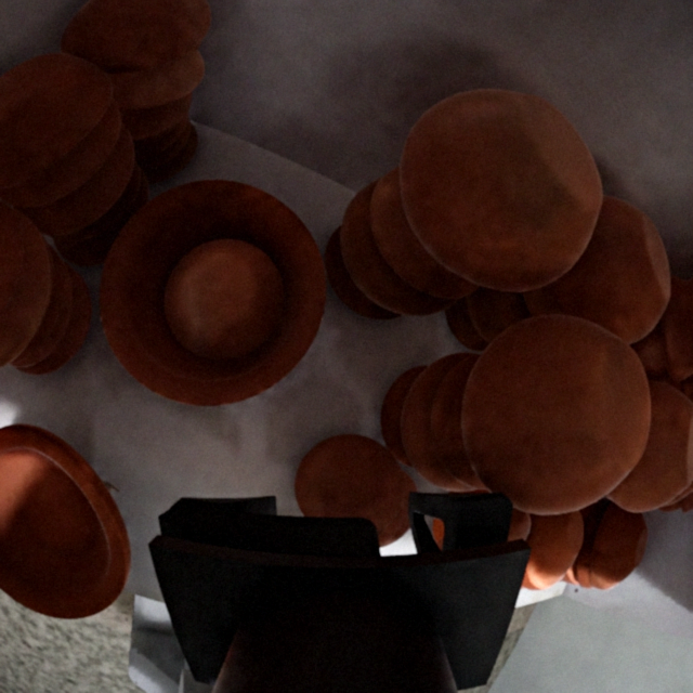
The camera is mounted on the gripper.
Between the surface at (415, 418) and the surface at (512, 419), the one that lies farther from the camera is the surface at (415, 418).
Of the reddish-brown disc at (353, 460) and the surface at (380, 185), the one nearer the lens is the surface at (380, 185).
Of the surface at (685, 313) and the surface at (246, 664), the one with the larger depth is the surface at (685, 313).
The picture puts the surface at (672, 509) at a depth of 20.5 centimetres.
